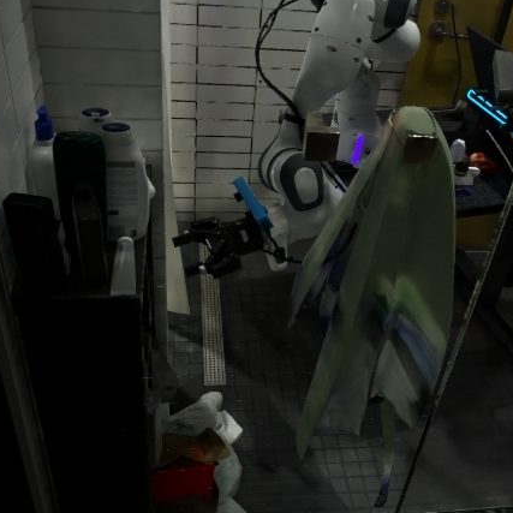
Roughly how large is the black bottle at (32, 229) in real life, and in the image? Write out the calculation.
Actual size ≈ 14.6 cm
Endpoints: (25, 193), (42, 279)
Apparent size = √((42 − 25)² + (279 − 193)²) = 88 px
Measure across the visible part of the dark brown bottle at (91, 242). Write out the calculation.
Actual size ≈ 14.6 cm
Endpoints: (85, 200), (97, 285)
Apparent size = √((97 − 85)² + (285 − 200)²) = 86 px
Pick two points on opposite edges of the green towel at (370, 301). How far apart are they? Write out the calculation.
Actual size ≈ 31.5 cm
Endpoints: (292, 289), (451, 315)
Apparent size = √((451 − 292)² + (315 − 289)²) = 161 px
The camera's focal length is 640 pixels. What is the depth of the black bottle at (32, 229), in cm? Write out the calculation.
Depth = focal length × actual size ÷ apparent size = 640 × 14.6 ÷ 88 = 106.2 cm
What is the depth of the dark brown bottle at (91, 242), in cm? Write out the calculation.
Depth = focal length × actual size ÷ apparent size = 640 × 14.6 ÷ 86 = 108.7 cm
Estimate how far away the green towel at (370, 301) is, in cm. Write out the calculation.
Depth = focal length × actual size ÷ apparent size = 640 × 31.5 ÷ 161 = 125.2 cm
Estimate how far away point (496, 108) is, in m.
1.25
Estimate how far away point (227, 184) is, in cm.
276.0
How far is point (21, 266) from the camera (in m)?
1.04
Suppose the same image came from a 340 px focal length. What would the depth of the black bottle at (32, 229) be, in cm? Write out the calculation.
Depth = focal length × actual size ÷ apparent size = 340 × 14.6 ÷ 88 = 56.4 cm
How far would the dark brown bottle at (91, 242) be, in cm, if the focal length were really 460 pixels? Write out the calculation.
Depth = focal length × actual size ÷ apparent size = 460 × 14.6 ÷ 86 = 78.1 cm
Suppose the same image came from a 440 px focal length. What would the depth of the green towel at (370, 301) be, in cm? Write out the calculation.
Depth = focal length × actual size ÷ apparent size = 440 × 31.5 ÷ 161 = 86.1 cm
